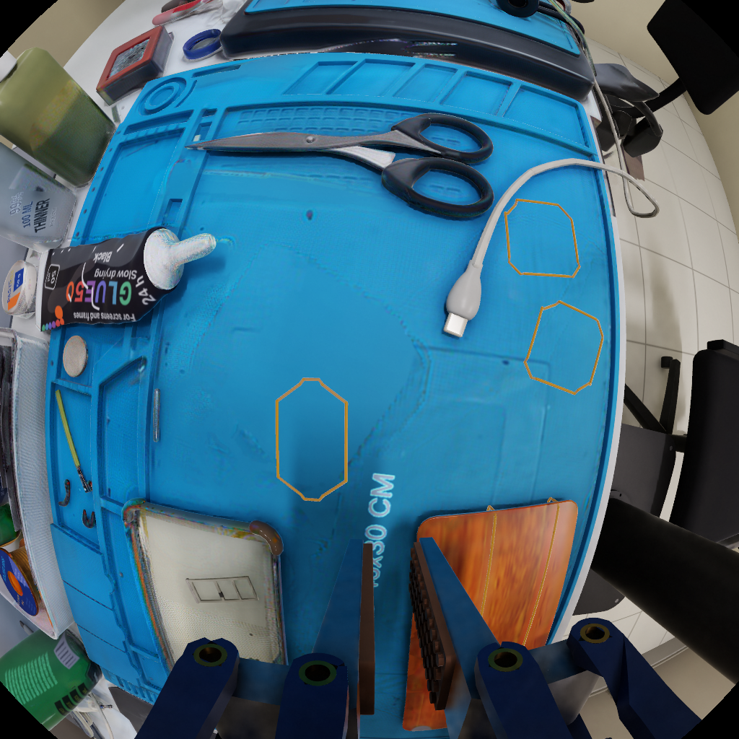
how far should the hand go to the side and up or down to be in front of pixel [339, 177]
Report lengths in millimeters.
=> 21 mm to the left, 157 mm up
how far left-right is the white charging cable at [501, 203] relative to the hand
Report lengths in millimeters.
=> 53 mm to the right
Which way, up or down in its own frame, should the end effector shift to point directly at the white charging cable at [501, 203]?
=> up
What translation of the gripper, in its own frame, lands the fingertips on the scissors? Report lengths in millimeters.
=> 13 mm to the right, 181 mm up, 31 mm forward
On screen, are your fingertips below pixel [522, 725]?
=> no
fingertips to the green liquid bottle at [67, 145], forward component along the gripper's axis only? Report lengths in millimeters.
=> 6 mm
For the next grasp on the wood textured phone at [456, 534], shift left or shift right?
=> right
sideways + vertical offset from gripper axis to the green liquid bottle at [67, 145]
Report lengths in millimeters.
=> 191 mm to the left, 202 mm up
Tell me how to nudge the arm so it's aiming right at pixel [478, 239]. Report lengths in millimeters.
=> 42 mm to the right, 125 mm up
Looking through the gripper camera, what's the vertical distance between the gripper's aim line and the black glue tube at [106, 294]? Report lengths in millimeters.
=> 101 mm up
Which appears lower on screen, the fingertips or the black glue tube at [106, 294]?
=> the fingertips
